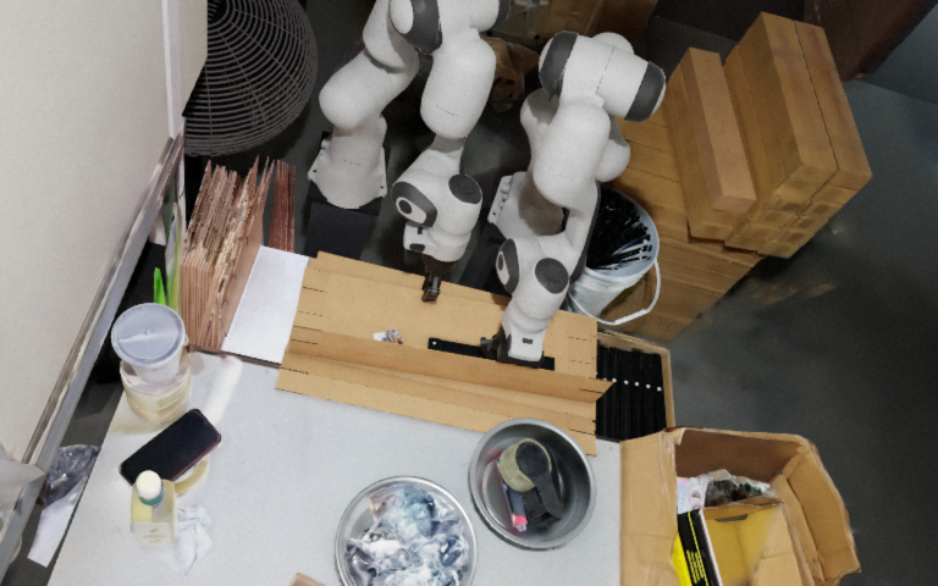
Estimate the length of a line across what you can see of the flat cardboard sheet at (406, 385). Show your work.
Actual size ≈ 66.7 cm
Endpoints: (283, 359), (592, 425)
Apparent size = √((592 - 283)² + (425 - 359)²) = 316 px
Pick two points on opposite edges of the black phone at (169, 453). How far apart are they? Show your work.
Actual size ≈ 8.4 cm
Endpoints: (155, 435), (184, 472)
Apparent size = √((184 - 155)² + (472 - 435)²) = 47 px
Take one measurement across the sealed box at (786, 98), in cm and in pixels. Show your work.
Actual size ≈ 11.5 cm
Endpoints: (769, 104), (813, 91)
Apparent size = √((813 - 769)² + (104 - 91)²) = 46 px
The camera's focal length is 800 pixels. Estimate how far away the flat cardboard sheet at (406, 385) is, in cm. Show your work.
Depth = focal length × actual size / apparent size = 800 × 66.7 / 316 = 168.9 cm
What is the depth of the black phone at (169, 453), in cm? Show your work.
Depth = focal length × actual size / apparent size = 800 × 8.4 / 47 = 143.0 cm
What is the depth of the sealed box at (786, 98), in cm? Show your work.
Depth = focal length × actual size / apparent size = 800 × 11.5 / 46 = 200.0 cm
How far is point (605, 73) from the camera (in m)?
1.326
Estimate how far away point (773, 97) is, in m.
2.122
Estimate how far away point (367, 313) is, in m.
1.744
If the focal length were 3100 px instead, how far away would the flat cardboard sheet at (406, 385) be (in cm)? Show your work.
Depth = focal length × actual size / apparent size = 3100 × 66.7 / 316 = 654.3 cm
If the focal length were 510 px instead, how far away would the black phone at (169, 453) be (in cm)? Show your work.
Depth = focal length × actual size / apparent size = 510 × 8.4 / 47 = 91.1 cm
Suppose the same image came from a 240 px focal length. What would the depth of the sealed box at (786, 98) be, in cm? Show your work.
Depth = focal length × actual size / apparent size = 240 × 11.5 / 46 = 60.0 cm
